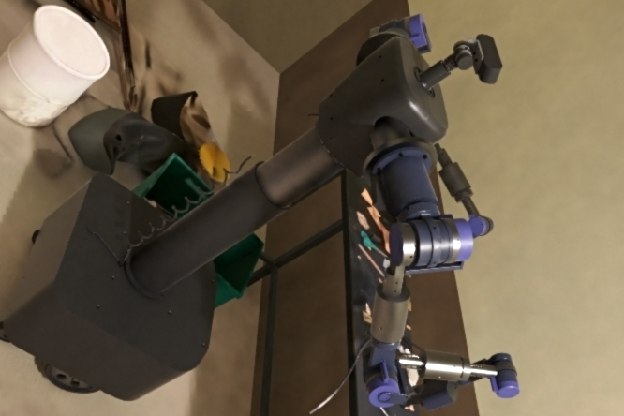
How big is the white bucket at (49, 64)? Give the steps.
Real span ≈ 47.4 cm
Edge pixels: (9, 116), (86, 23)
Span in the image = √((86 − 9)² + (116 − 23)²) = 121 px
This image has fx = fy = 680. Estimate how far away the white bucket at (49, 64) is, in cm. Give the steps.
Depth = focal length × real span ÷ span in the image = 680 × 47.4 ÷ 121 = 266.4 cm
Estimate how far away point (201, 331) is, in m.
2.31
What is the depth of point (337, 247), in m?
3.12
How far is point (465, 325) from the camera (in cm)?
234.3
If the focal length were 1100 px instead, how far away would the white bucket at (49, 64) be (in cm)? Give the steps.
Depth = focal length × real span ÷ span in the image = 1100 × 47.4 ÷ 121 = 430.9 cm
